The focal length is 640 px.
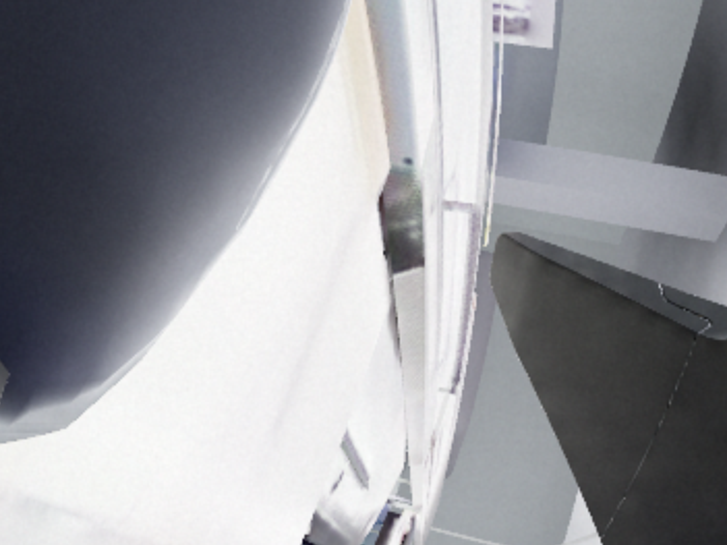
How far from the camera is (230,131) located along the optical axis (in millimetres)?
126

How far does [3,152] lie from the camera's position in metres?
0.070

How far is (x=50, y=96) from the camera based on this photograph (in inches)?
2.88

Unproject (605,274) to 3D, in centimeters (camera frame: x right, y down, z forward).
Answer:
(3.8, 0.1, 9.5)

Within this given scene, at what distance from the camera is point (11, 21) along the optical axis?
0.062m

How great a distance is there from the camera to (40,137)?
0.245 feet

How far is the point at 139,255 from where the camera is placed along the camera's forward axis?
0.113 m

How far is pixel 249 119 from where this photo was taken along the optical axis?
13.2cm

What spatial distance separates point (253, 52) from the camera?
0.120 meters

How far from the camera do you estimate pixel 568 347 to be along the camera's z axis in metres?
0.099
